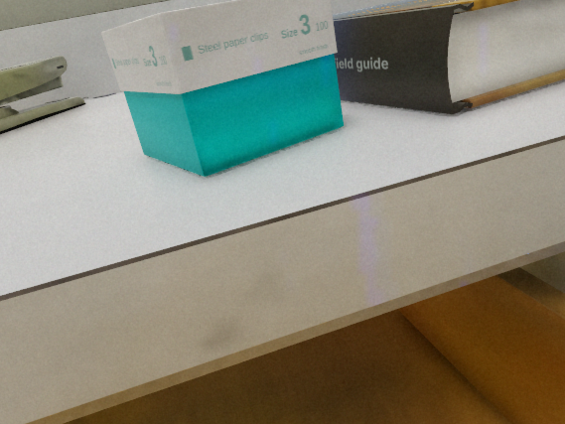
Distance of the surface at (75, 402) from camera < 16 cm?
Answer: yes
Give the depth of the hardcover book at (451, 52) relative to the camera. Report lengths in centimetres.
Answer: 18.2
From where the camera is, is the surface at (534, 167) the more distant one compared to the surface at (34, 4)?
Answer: no
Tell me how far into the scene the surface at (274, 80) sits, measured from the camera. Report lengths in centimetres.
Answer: 17.7
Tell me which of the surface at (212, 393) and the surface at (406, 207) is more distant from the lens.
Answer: surface at (212, 393)
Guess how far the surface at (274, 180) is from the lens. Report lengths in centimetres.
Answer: 15.2
